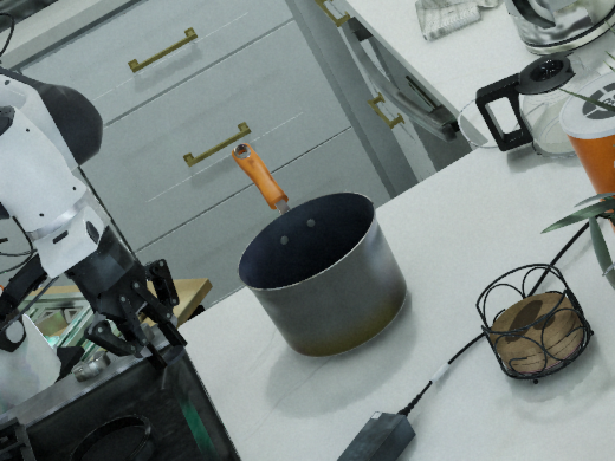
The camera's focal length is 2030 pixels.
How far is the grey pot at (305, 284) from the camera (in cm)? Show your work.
Physical span ≈ 18.9 cm
Edges: (236, 271), (376, 214)
Span in the image = √((376 - 236)² + (271 - 214)²) = 151 px
Depth = focal length × physical span / span in the image = 2030 × 18.9 / 151 = 254.1 cm
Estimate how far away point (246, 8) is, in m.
4.08
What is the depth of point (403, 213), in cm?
276.1
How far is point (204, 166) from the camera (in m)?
4.18
